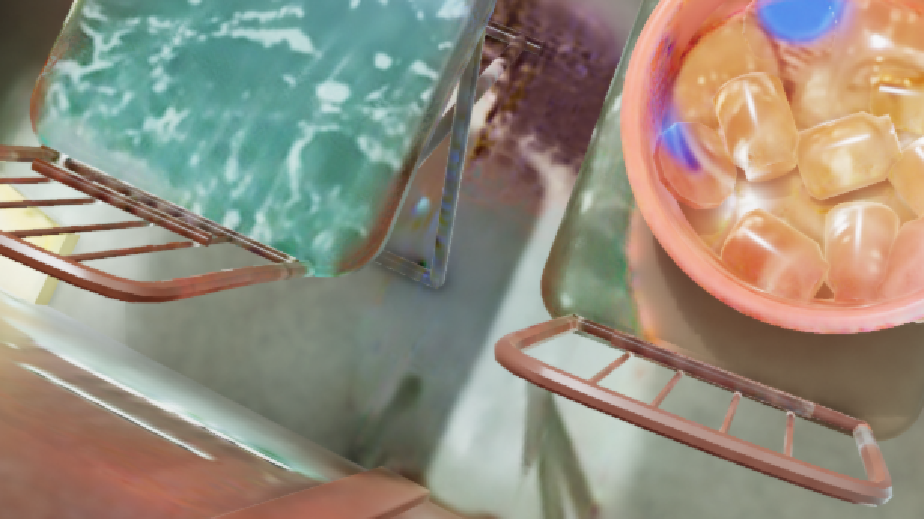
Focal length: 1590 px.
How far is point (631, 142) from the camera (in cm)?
132.9
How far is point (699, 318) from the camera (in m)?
1.42
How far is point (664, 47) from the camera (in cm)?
135.4
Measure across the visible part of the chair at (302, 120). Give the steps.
Real size ≈ 46.1 cm
Endpoints: (64, 19), (460, 187)
Size in pixels = √((460 − 64)² + (187 − 19)²) = 430 px
